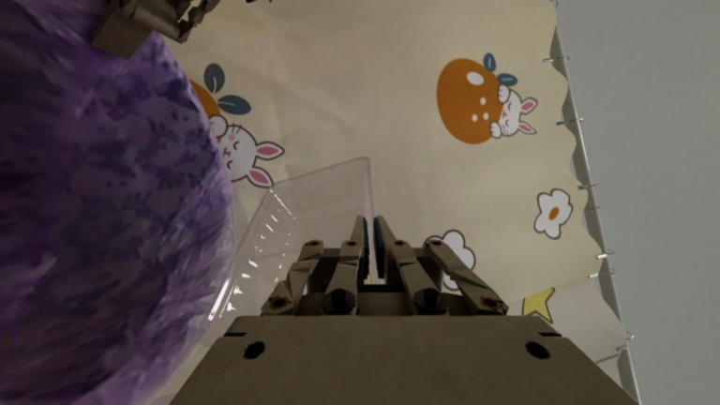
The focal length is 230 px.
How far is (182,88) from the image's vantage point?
0.723 feet

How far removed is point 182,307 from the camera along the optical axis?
0.184 metres

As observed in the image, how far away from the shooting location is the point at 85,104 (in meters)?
0.201

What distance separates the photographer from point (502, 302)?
0.071 m

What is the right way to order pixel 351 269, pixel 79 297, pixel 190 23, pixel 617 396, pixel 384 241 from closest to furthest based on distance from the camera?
pixel 617 396 → pixel 351 269 → pixel 384 241 → pixel 190 23 → pixel 79 297

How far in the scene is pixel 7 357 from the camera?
14.1 cm

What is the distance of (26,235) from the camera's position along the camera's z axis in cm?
21.9

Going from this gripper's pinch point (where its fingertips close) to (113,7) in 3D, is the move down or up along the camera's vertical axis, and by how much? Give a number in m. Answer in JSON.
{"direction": "up", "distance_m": 0.144}

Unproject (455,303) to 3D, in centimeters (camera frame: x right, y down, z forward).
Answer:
(3.2, 3.4, 7.7)

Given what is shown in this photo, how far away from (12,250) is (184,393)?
0.343 metres

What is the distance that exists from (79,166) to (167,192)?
0.074m

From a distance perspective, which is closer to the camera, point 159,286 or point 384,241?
point 384,241

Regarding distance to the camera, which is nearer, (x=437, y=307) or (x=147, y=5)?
(x=437, y=307)

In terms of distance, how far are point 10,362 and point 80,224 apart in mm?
141

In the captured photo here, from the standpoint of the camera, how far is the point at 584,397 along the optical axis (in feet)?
0.131

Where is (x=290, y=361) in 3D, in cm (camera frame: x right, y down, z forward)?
(-1.4, 3.2, 4.7)

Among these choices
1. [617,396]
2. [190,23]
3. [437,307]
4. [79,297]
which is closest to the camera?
[617,396]

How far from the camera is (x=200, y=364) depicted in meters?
0.046

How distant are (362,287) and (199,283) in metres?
0.196

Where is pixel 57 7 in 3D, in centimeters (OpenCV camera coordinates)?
(-18.8, -12.1, 14.2)

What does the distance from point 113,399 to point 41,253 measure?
220mm

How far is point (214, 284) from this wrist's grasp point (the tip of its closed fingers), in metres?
0.155

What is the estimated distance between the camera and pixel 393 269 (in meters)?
0.110

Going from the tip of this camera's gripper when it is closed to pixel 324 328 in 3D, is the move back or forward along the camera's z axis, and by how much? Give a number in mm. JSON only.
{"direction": "back", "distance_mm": 119}

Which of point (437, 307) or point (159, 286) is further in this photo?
point (159, 286)

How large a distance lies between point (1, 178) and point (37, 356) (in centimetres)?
20.1

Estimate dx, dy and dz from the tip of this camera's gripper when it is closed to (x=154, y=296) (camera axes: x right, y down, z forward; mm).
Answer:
(-179, 58, 16)
